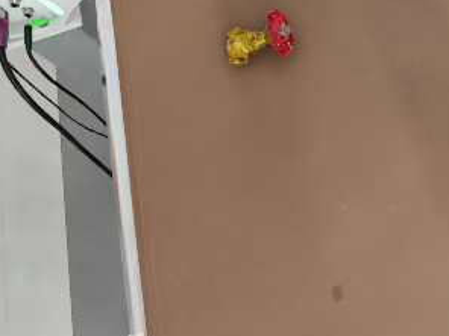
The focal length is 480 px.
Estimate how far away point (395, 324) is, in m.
0.466
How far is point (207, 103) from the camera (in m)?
0.565
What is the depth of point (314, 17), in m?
0.570
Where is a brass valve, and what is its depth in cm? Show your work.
Position in the image: (281, 35)
Opposite edges: (227, 43), (291, 29)
Span in pixels = sqrt((291 - 227)^2 + (43 - 29)^2) = 66 px
Physical span ≈ 7.6 cm
Distance from the camera = focal length * physical span / span in pixels = 480 * 7.6 / 66 = 55.3 cm
